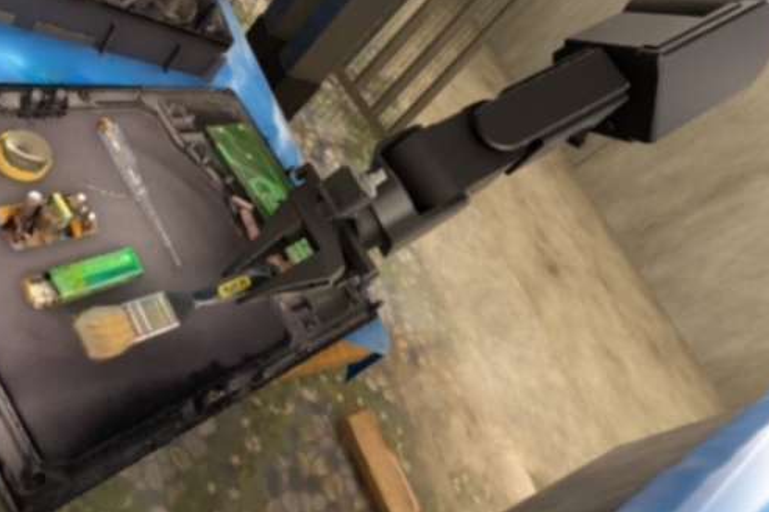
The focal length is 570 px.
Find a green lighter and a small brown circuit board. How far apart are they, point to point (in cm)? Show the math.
Green lighter: pixel (72, 284), depth ≈ 38.8 cm
Small brown circuit board: pixel (28, 217), depth ≈ 38.9 cm
Difference in the image plane ≈ 5.5 cm
Depth difference = 38.9 - 38.8 = 0.1 cm
Total distance = √(difference in the image plane² + depth difference²) = √(5.5² + 0.1²) = 5.5 cm
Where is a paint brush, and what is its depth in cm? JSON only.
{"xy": [102, 337], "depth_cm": 34.3}
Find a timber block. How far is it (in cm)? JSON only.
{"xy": [368, 445], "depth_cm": 136.2}
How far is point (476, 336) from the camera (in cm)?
204.5
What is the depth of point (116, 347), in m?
0.35
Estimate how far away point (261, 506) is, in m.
1.16
